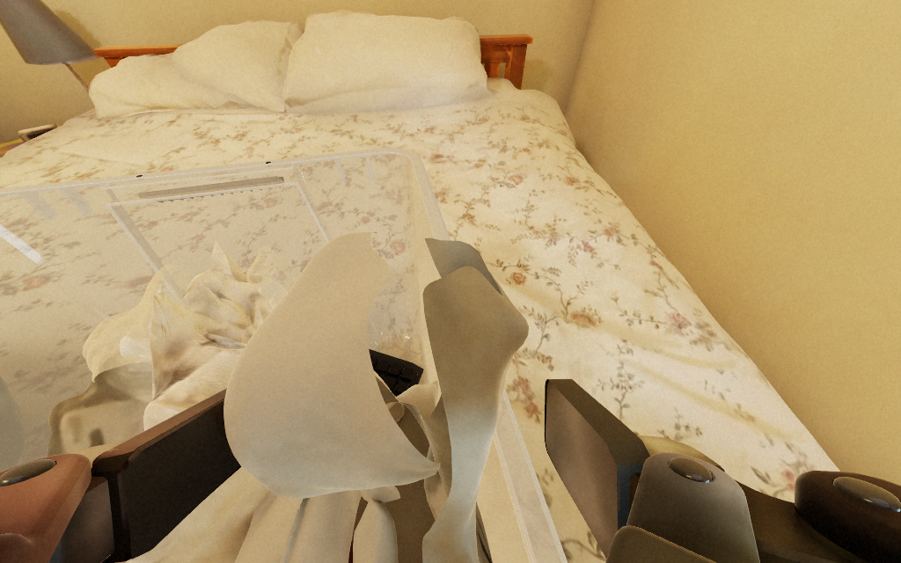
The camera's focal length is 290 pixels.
The alignment correction needed for the point at x=772, y=448 in the gripper's frame is 31.9 centimeters to the right and 12.4 centimeters down.
The side-to-side move that centers the gripper on the point at x=264, y=557 is 8.1 centimeters to the left.
The side-to-side move that centers the gripper on the point at x=677, y=387 is 26.0 centimeters to the right.
Moving straight along its axis, the tool tip reaches the level of the point at x=772, y=448 after 16.9 centimeters.
